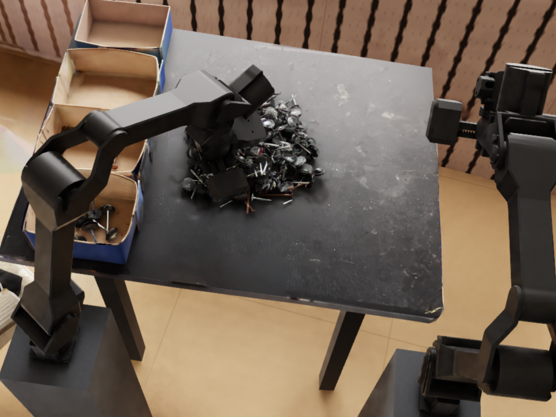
Prompt: Along the viewing direction, how far away is the surface at <275, 191>?
Response: Its depth is about 1.30 metres.

Prompt: How far from the surface at <17, 248> is the surface at <182, 196>?
Response: It comes to 0.30 metres.

Prompt: Find the depth of the surface at <182, 196>.
Response: It's about 1.28 metres away.

Prompt: Where along the depth axis is the surface at <103, 197>, counting from the camera?
Response: It's about 1.27 metres away.

Prompt: Quick check: how far is the surface at <391, 362> from the surface at <267, 257>?
Response: approx 0.28 metres

